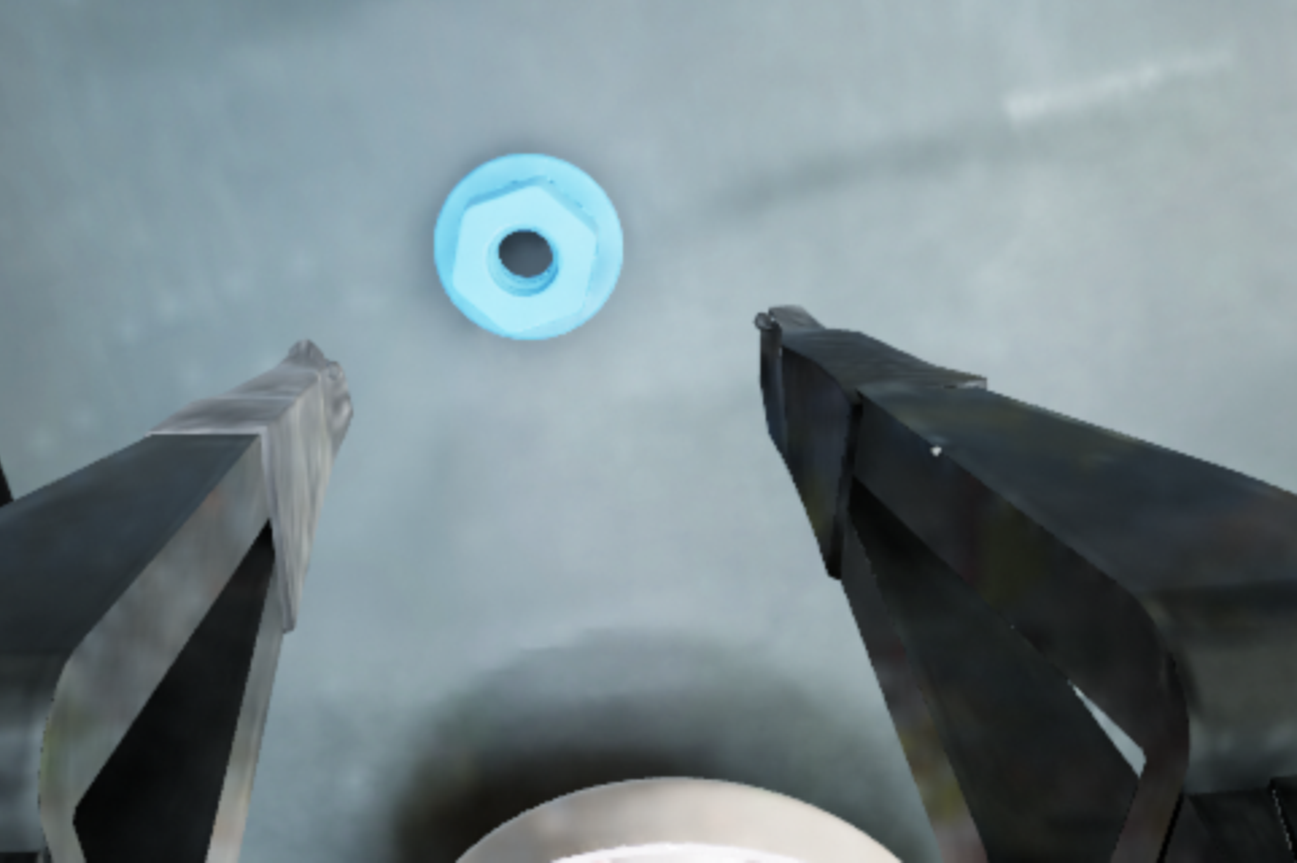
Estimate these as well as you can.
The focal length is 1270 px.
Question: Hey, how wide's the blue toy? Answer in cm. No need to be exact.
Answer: 3 centimeters

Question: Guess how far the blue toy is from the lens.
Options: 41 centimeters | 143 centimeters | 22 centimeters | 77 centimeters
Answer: 22 centimeters

